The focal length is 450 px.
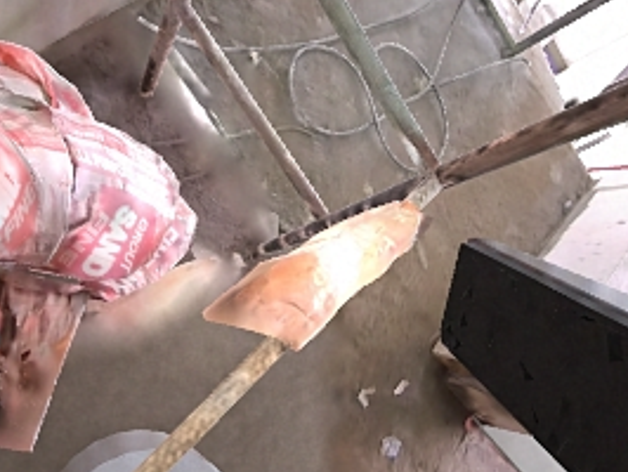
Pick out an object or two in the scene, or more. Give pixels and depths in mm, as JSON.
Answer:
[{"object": "sand bag", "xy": [112, 185], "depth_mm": 838}, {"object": "orange sack", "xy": [284, 305], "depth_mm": 635}]

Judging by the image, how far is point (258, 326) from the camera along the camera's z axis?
62.4cm

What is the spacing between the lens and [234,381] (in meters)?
0.585

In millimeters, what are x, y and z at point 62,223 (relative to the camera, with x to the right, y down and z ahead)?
(-446, -15, 727)

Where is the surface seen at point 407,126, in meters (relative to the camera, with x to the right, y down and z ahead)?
(0.131, -0.161, 0.847)

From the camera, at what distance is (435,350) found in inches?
69.98

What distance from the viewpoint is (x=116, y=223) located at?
0.849 m

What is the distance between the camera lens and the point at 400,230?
2.529 ft

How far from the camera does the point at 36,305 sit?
875mm

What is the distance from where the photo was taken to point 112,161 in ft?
2.831

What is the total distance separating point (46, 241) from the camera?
677 millimetres
